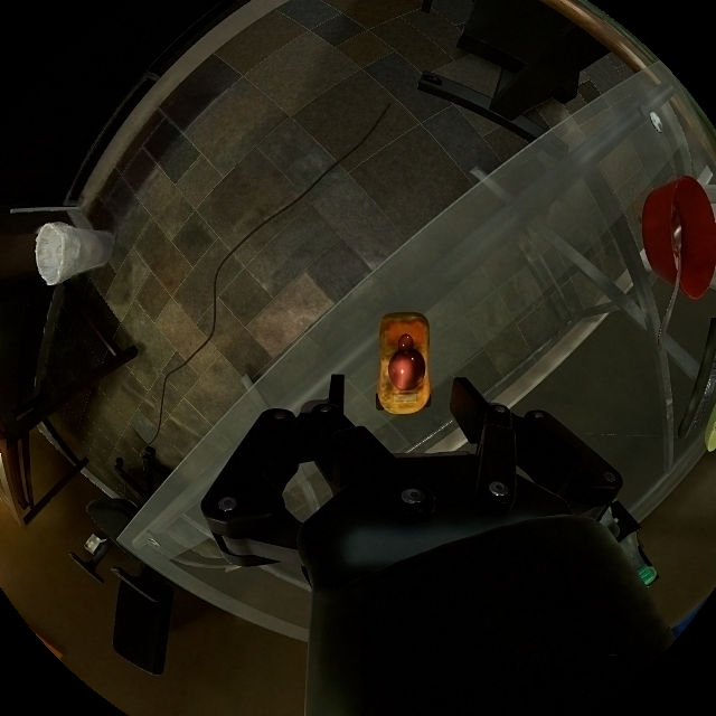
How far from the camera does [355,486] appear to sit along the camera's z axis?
8.1 cm

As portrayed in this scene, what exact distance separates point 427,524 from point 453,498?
1.3cm

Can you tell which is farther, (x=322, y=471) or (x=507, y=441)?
(x=322, y=471)

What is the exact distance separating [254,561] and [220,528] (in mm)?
19

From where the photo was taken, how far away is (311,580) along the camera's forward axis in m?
0.054

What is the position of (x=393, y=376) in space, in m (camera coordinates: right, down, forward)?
(0.024, 0.013, 0.198)

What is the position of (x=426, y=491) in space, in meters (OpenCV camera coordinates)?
(0.018, 0.036, 0.071)

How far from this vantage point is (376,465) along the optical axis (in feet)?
0.264

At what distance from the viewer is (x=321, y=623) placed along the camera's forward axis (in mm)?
38

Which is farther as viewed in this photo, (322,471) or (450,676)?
(322,471)

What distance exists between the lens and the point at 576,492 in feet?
0.238

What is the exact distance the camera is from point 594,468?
77mm

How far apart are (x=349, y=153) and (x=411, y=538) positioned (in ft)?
3.254

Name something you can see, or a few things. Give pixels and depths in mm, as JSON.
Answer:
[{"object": "silver spoon", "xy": [669, 311], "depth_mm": 133}, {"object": "office chair", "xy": [141, 609], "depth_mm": 745}, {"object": "black remote control", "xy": [684, 420], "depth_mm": 234}, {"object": "small yellow toy", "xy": [405, 380], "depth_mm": 195}, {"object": "whitish hollow cylinder", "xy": [85, 247], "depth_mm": 696}]

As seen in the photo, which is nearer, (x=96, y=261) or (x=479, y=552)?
(x=479, y=552)

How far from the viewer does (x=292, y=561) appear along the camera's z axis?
67 mm

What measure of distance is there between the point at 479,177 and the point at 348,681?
1052 millimetres

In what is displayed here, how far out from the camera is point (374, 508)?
72 millimetres
